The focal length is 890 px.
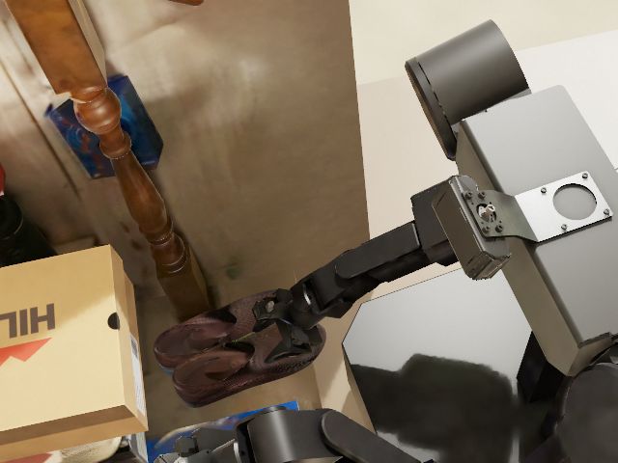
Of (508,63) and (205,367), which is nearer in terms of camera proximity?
(508,63)

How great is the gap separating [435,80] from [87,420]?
550 millimetres

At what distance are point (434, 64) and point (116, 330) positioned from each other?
0.475 metres

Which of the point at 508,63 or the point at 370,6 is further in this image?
the point at 370,6

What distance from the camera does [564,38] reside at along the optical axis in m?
2.199

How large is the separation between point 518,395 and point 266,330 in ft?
1.470

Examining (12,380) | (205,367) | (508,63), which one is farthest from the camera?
(205,367)

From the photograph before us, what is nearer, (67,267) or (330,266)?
(67,267)

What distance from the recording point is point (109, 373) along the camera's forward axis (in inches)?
40.04

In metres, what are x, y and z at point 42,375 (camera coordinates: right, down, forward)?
(-0.307, 0.167, 1.024)

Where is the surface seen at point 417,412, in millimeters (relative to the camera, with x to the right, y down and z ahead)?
(187, 312, 1529)

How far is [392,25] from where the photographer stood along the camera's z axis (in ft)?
7.450

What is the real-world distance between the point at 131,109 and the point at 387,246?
43.4 centimetres

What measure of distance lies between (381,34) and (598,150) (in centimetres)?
147.1

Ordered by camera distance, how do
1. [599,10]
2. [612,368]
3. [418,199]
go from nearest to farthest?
1. [612,368]
2. [418,199]
3. [599,10]

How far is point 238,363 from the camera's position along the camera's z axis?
1.574 meters

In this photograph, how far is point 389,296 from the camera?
1637 millimetres

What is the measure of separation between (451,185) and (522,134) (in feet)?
0.409

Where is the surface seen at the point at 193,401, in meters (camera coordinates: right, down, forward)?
(-0.199, 0.293, 1.526)

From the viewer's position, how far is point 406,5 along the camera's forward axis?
2.298m

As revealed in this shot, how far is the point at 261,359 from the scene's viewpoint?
1.519m

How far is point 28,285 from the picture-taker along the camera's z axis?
3.548 feet

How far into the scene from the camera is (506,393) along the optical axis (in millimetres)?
1530
